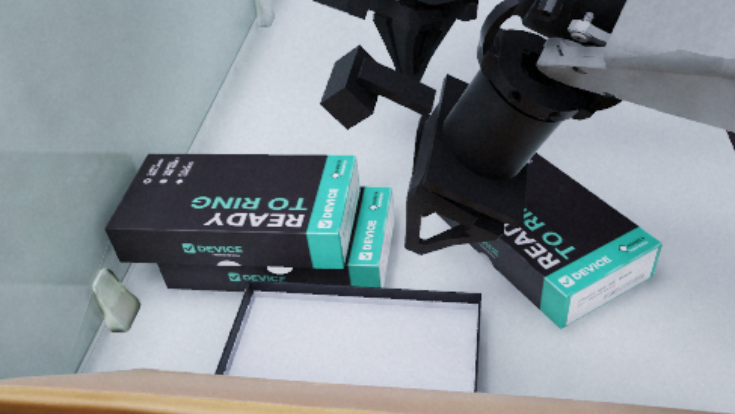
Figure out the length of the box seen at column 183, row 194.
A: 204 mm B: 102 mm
A
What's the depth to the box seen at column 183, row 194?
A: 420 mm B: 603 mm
B
